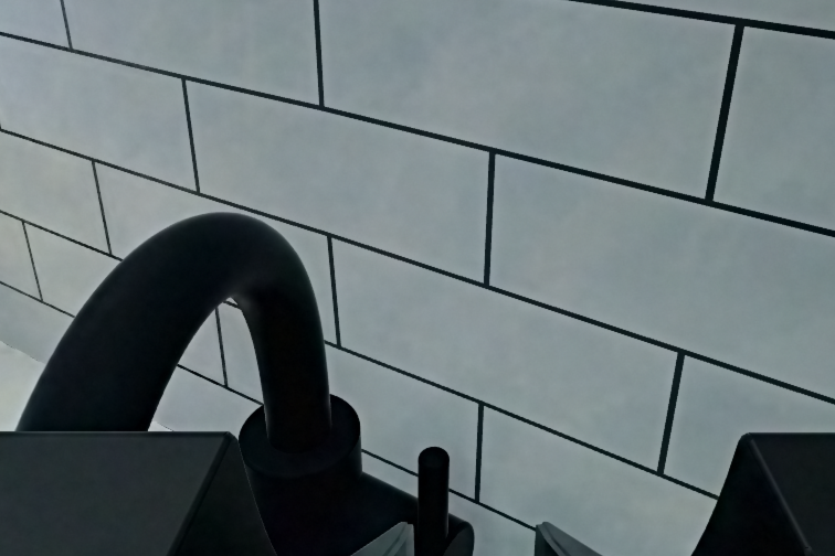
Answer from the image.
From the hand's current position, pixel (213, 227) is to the left.
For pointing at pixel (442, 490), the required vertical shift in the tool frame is down.
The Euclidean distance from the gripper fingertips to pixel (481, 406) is 5.8 centimeters.
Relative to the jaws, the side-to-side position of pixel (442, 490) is 0.8 centimeters left.
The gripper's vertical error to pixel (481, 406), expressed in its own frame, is 1.6 centimeters down.
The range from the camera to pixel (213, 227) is 13.6 centimeters.
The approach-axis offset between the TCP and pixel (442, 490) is 2.8 centimeters.
